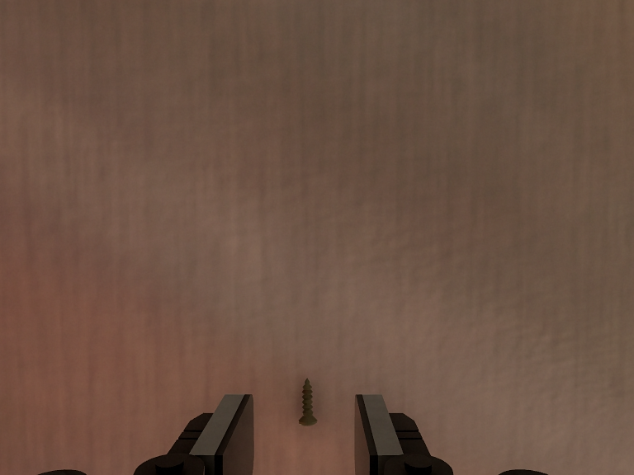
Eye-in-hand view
Prompt: How far is the screw at pixel (307, 414) from me, looking through this camera? Give it in millimetres. Just the number.
Response: 169

Prompt: Work out how far point (409, 465) is from the camera's viewpoint. Give it in millimetres. Just the number.
Response: 91

Prompt: Please compute the straight-line distance between point (374, 441) and the screw at pixel (307, 414). Give it in millimetres. Just the number.
Response: 66

